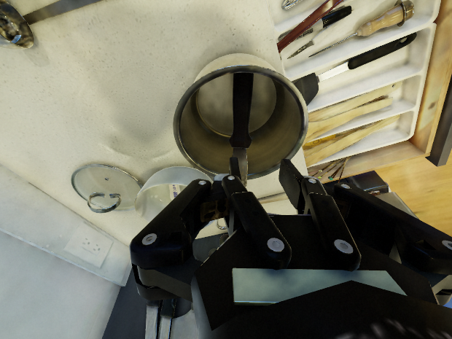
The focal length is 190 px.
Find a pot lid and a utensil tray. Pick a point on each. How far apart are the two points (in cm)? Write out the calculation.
Pot lid: pixel (108, 193), depth ≈ 45.0 cm
Utensil tray: pixel (412, 70), depth ≈ 41.4 cm
Gap in the image plane ≈ 74.0 cm
Depth gap = 45.0 - 41.4 = 3.6 cm
Straight-line distance = √(gap in the image plane² + depth gap²) = √(74.0² + 3.6²) = 74.1 cm
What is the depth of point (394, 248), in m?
0.088
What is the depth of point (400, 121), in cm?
51.5
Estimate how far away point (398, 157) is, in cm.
51.1
